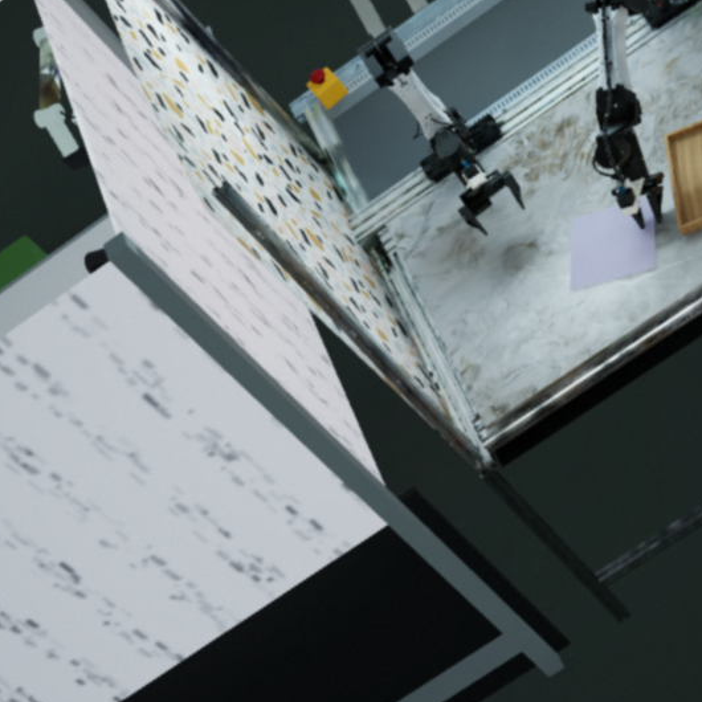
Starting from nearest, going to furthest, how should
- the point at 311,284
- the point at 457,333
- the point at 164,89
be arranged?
the point at 311,284 → the point at 164,89 → the point at 457,333

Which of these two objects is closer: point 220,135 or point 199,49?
point 220,135

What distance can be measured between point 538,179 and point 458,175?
0.669 feet

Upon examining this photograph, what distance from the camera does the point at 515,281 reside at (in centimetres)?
455.1

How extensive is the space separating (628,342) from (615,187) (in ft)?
1.12

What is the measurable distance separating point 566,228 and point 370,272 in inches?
19.42

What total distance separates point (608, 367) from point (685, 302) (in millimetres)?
205

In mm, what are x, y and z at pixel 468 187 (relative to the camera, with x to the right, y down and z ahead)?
(252, -352, 4528)

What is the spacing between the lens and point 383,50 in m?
4.55

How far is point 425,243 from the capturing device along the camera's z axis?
187.44 inches

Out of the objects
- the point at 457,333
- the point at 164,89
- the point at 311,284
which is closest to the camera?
the point at 311,284

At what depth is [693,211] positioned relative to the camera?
4.38 metres

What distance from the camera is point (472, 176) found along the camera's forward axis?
14.661 ft

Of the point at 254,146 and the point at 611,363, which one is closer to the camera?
the point at 611,363

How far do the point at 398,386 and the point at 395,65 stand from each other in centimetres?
77.5

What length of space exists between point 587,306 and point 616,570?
2.282 ft

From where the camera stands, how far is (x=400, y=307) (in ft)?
15.57

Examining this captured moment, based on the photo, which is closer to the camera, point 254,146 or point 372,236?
point 254,146

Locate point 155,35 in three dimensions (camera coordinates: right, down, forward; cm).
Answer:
(-41.1, -66.5, 443.9)

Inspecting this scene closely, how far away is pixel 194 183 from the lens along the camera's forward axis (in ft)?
12.46

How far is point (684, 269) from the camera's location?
432.2 centimetres

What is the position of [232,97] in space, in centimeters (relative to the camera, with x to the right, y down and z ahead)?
(-26.5, -56.6, 470.5)

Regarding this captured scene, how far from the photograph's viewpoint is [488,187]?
4.53 m
